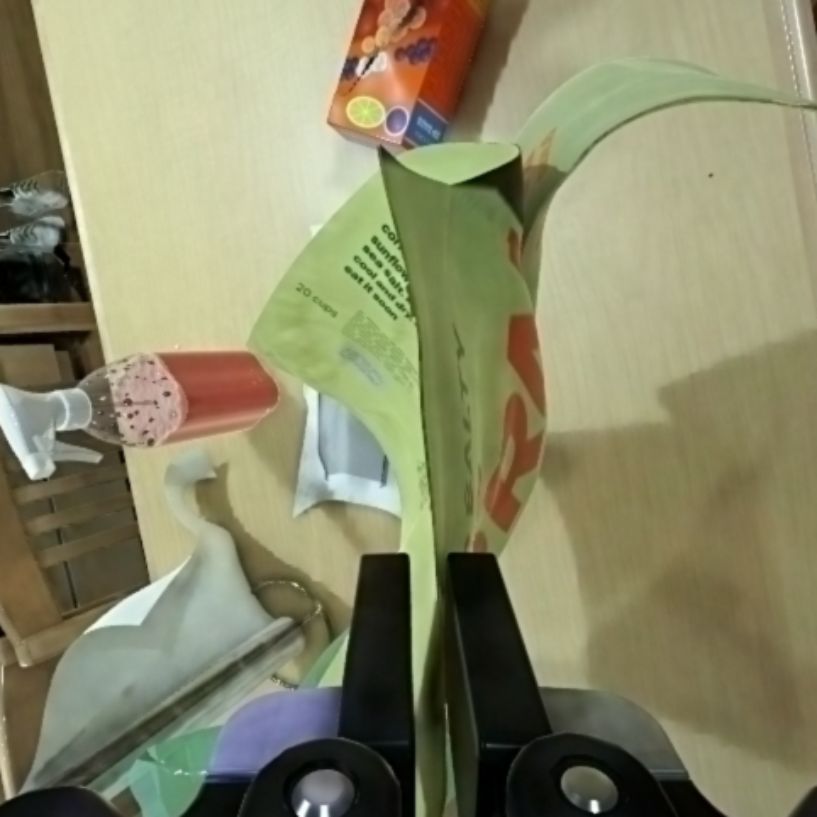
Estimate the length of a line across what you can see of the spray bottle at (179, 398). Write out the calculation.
Actual size ~ 8.4 cm
Endpoints: (172, 351), (186, 442)
Size in the image = sqrt((186 - 172)**2 + (442 - 351)**2) = 92 px
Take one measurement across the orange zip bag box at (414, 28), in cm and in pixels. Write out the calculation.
Actual size ~ 9.3 cm
Endpoints: (361, 11), (474, 49)
Size in the image = sqrt((474 - 361)**2 + (49 - 11)**2) = 119 px
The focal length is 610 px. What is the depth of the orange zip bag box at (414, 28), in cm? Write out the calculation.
Depth = focal length * actual size / size in the image = 610 * 9.3 / 119 = 47.7 cm
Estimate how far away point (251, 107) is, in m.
0.601
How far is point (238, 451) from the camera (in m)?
0.663
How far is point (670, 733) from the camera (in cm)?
47.9
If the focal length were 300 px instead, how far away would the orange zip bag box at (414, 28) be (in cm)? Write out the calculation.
Depth = focal length * actual size / size in the image = 300 * 9.3 / 119 = 23.4 cm
